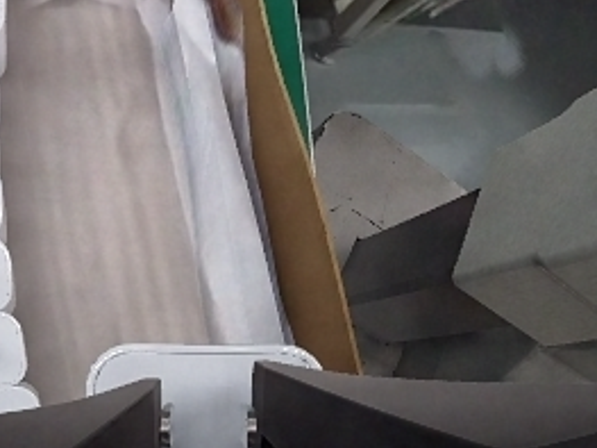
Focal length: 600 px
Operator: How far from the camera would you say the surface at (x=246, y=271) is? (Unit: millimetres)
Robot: 251 mm
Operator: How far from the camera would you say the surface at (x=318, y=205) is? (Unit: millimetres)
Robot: 231 mm
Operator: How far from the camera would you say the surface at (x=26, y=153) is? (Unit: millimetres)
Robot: 243 mm
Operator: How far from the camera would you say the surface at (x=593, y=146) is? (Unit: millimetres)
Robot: 470 mm
